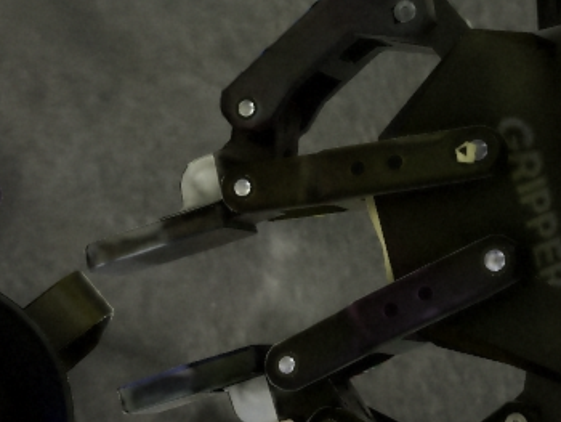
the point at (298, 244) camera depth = 0.67 metres
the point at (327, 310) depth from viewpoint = 0.67 metres
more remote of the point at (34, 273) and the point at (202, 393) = the point at (34, 273)
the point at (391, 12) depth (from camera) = 0.46 metres
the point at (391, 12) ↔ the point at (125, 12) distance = 0.24 metres
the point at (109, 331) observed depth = 0.65 metres
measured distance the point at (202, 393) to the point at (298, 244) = 0.20 metres
